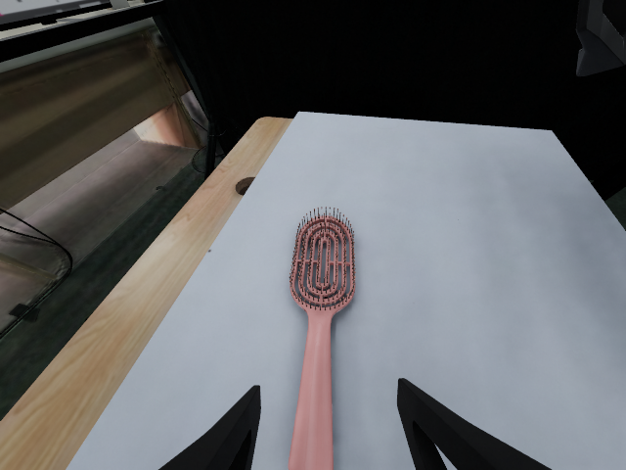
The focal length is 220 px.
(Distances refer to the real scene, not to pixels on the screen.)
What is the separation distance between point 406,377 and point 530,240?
0.23 metres

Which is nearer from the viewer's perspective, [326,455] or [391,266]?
[326,455]

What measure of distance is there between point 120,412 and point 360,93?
1.35 m

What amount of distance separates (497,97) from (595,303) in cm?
121.7

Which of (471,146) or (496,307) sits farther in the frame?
(471,146)

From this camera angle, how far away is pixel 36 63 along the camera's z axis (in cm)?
83.4

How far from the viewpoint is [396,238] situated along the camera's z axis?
0.893 feet

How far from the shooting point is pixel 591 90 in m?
0.90

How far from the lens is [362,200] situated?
31.5cm

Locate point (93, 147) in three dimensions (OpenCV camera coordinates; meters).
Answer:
(-1.074, -0.428, 1.055)

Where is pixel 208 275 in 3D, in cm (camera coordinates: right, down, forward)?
(-12.2, 4.8, 25.3)

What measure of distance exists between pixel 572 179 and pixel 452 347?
341mm

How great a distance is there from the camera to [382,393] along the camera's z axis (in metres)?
0.18

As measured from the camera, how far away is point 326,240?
262 millimetres

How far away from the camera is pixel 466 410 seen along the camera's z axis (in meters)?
0.17

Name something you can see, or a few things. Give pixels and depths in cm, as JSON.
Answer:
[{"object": "pink hairbrush", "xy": [315, 372], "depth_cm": 17.0}]

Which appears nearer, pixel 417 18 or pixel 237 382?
pixel 237 382

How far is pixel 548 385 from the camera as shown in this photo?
0.18 metres
